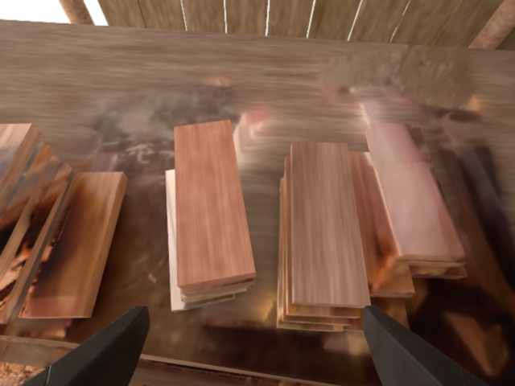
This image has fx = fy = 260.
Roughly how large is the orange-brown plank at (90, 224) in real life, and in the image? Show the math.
True span ≈ 19.8 cm
Opposite edges: (54, 318), (111, 172)
Span in the image = √((111 - 54)² + (318 - 172)²) = 157 px
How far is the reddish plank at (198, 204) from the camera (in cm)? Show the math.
True span ≈ 7.2 cm
Opposite edges: (175, 208), (242, 197)
Span in the image = √((242 - 175)² + (208 - 197)²) = 68 px
Distance = focal length × true span / span in the image = 260 × 7.2 / 68 = 27.5 cm
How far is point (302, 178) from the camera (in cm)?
31.7
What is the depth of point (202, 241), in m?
0.26
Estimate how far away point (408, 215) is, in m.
0.31
